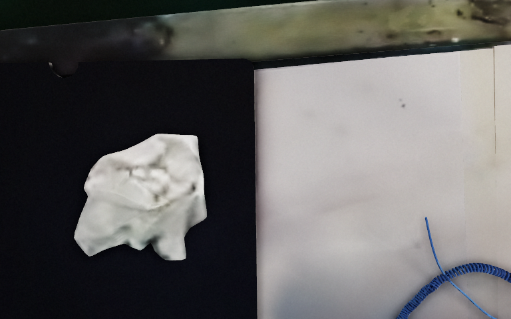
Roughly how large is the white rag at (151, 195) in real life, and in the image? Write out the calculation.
True span ≈ 12.0 cm
Edges: (86, 193), (204, 198)
Span in the image = √((204 − 86)² + (198 − 193)²) = 118 px
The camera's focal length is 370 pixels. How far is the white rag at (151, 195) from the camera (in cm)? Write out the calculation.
Distance from the camera = focal length × true span / span in the image = 370 × 12.0 / 118 = 37.6 cm
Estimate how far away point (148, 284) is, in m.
0.396
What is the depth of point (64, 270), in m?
0.399
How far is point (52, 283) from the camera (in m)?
0.401
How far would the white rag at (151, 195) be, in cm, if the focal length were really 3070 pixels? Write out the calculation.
Distance from the camera = focal length × true span / span in the image = 3070 × 12.0 / 118 = 312.2 cm
